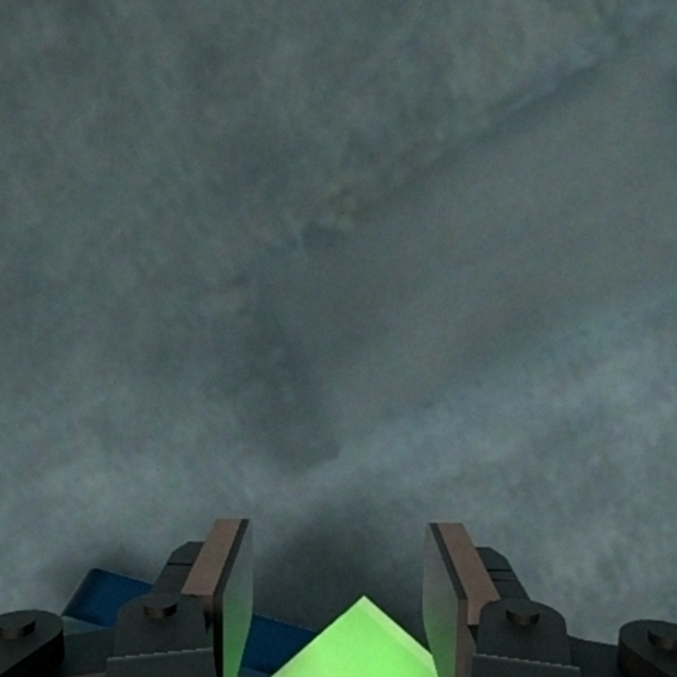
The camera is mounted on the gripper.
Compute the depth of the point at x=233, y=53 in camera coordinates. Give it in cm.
19.9
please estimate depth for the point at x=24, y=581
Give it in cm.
23.0
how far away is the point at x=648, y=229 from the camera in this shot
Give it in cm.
20.8
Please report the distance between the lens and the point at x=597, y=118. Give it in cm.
20.2
